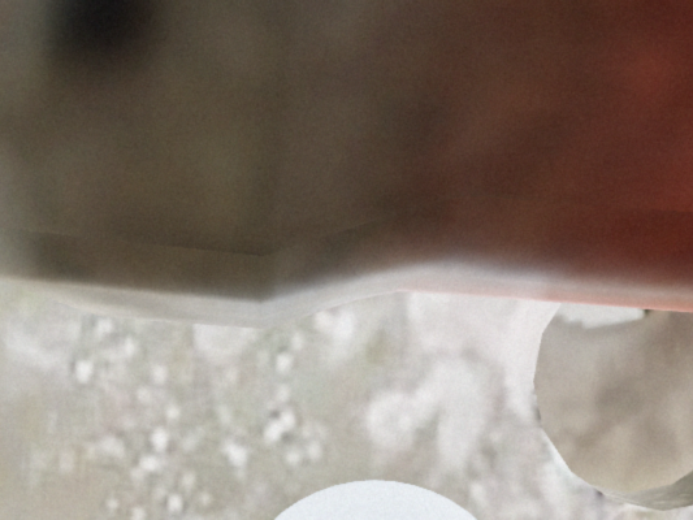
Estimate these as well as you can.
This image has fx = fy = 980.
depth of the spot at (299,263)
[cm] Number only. 6.2
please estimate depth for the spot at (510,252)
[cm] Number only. 7.1
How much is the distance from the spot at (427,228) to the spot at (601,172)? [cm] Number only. 1.2
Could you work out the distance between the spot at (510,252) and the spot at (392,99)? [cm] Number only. 1.6
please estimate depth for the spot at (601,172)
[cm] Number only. 6.5
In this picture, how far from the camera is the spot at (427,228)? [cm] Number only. 6.7
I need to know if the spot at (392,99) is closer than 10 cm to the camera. Yes.
